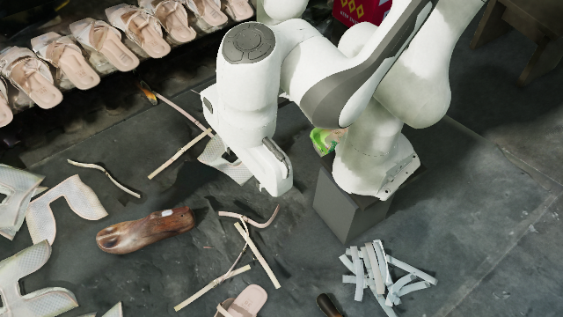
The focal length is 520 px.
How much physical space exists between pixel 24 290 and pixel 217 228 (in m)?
0.488

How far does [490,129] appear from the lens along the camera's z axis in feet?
5.374

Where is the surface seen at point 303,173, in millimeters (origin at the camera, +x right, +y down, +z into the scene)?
(65, 45, 1498)

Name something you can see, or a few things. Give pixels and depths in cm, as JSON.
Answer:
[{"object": "pink sandal", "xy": [34, 76], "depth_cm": 136.7}, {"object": "off-white strip", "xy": [367, 258], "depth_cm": 134.5}]

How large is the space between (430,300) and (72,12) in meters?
1.291

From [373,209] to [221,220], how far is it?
0.406 metres

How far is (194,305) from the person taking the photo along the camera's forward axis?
1.253m

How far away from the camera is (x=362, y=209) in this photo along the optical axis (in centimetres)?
120.9

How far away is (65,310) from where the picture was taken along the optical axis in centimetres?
122.7

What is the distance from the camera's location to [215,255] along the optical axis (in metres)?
1.333

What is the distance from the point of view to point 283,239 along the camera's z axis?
1371mm

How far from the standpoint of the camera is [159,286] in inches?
50.26

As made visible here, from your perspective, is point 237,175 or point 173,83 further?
point 173,83

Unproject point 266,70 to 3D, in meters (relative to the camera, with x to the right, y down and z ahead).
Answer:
(-0.020, -0.113, 0.661)

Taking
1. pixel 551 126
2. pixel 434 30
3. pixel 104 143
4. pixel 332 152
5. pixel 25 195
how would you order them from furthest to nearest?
pixel 551 126, pixel 104 143, pixel 25 195, pixel 332 152, pixel 434 30

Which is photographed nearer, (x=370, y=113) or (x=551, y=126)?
(x=370, y=113)

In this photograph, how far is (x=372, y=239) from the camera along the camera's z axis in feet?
4.545

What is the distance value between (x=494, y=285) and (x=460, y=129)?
0.512m
